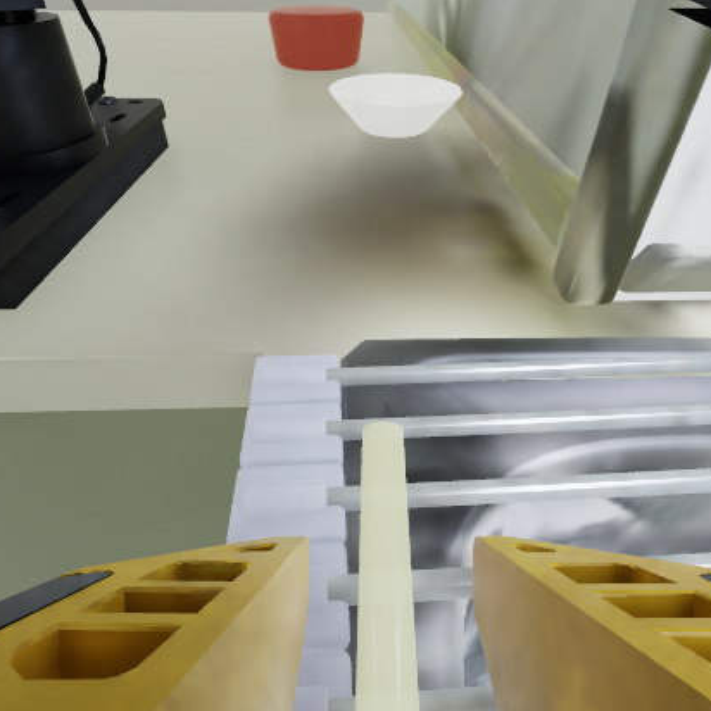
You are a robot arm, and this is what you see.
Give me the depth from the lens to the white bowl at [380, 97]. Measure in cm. About 34.9cm.
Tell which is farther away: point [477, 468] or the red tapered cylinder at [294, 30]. I think the red tapered cylinder at [294, 30].
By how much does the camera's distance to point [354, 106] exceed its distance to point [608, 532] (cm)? Close to 12.8cm.
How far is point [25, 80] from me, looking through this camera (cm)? Around 18.2cm.
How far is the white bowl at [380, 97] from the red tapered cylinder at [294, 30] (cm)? Approximately 18.0cm.
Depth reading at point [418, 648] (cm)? It's about 10.6cm away.
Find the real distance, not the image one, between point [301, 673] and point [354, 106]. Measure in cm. The distance is about 30.3cm.
